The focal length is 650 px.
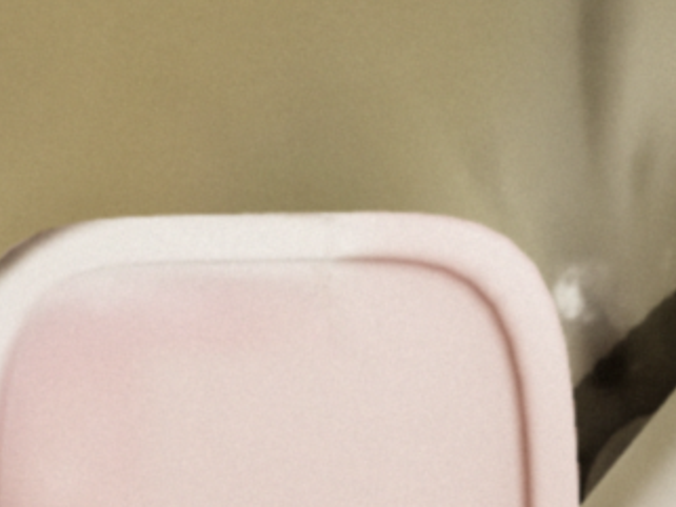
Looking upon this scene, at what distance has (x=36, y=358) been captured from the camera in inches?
2.83

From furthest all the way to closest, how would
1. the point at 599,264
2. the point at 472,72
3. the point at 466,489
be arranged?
the point at 599,264 → the point at 472,72 → the point at 466,489

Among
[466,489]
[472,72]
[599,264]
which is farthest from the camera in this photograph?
[599,264]

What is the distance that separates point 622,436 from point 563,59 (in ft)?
0.354

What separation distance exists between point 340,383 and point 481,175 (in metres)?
0.107

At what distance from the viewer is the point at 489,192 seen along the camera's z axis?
172 millimetres

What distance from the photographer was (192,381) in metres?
0.073

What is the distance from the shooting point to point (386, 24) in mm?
142

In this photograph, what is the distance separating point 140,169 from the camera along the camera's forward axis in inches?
4.70

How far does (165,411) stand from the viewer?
72 mm

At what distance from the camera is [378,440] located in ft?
0.243

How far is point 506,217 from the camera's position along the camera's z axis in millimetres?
176

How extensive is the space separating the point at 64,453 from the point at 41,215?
51mm

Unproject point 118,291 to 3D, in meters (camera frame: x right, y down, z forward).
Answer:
(-0.026, 0.004, 0.073)

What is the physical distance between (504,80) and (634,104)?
3.8cm

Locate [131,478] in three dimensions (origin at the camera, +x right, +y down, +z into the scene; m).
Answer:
(-0.024, 0.026, 0.071)

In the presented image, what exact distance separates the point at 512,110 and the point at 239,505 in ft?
0.410

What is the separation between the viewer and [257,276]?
7.5cm

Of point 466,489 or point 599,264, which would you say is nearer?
point 466,489

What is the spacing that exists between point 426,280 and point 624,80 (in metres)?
0.122

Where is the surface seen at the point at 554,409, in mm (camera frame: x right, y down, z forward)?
(24, 17, 74)
